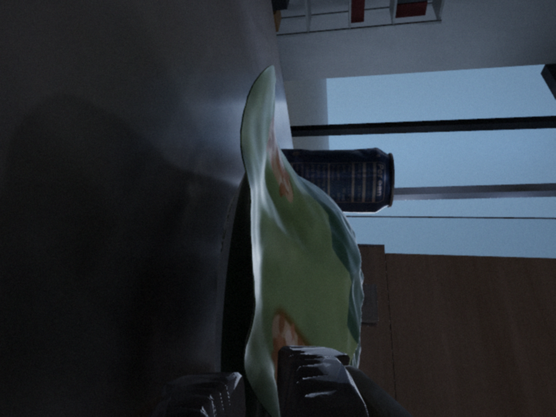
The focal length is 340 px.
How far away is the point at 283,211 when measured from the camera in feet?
0.336

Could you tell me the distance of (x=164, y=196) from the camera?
0.145 metres

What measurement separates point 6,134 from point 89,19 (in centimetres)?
4.7

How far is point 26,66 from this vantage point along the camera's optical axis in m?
0.082

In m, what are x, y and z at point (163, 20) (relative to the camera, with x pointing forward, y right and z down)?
(0.143, -0.048, -0.079)

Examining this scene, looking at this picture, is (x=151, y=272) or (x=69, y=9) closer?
(x=69, y=9)

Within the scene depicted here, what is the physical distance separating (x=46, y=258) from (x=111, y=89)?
0.057 metres

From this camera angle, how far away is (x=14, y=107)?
79 mm

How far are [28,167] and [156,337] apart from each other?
0.085 metres

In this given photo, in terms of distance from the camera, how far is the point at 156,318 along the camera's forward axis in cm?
14.0

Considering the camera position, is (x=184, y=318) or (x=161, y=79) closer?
(x=161, y=79)

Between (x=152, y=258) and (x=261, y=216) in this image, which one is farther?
(x=152, y=258)

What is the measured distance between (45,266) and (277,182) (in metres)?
0.065

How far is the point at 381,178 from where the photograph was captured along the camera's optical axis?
1.027 ft

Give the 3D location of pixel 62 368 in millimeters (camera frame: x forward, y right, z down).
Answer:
(93, -58, 43)

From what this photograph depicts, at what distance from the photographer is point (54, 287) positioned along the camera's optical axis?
0.296ft

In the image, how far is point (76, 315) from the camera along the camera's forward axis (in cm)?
9.8
